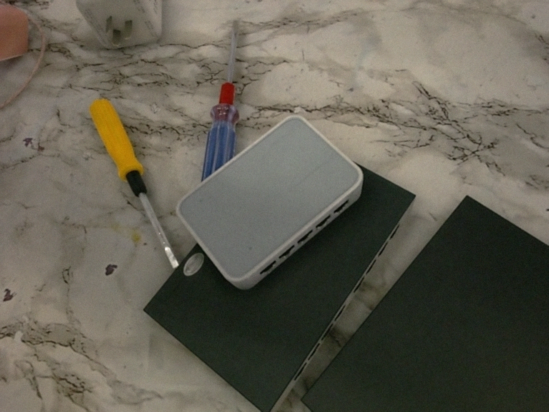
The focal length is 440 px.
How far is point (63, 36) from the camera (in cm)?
42.9
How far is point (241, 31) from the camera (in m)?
0.395
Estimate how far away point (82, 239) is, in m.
0.331
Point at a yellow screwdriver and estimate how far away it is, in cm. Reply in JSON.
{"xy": [105, 123], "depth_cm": 34.9}
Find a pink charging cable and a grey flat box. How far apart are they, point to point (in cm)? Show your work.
Pink charging cable: at (41, 54), depth ≈ 41.8 cm
Grey flat box: at (233, 227), depth ≈ 26.2 cm
Offset across the image ≈ 25.4 cm
Depth offset = 41.8 - 26.2 = 15.6 cm
Distance = √(offset across the image² + depth offset²) = √(25.4² + 15.6²) = 29.8 cm
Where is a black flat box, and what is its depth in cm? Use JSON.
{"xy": [303, 289], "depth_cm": 26.3}
